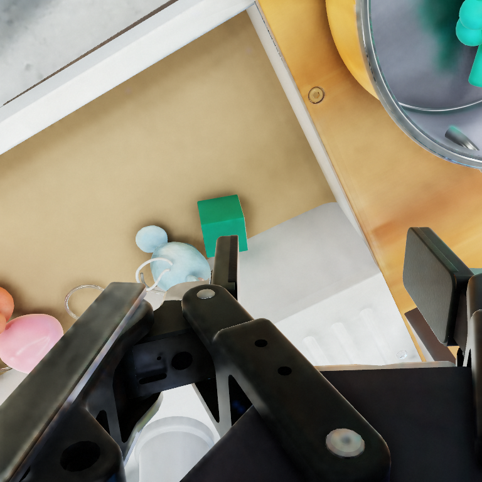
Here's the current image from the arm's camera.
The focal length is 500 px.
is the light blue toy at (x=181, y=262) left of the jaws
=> yes
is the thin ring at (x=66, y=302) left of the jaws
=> yes
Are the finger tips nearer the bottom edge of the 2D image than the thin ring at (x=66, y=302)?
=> no
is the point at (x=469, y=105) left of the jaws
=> no
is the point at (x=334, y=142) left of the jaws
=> no
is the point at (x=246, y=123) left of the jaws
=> yes
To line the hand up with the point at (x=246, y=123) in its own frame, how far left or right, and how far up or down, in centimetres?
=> left by 1.9, up by 1.1
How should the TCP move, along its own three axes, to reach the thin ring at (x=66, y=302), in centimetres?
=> left by 15.2, down by 12.0, forward by 17.3
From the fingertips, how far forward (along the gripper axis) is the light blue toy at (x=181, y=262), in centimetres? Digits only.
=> 15.1
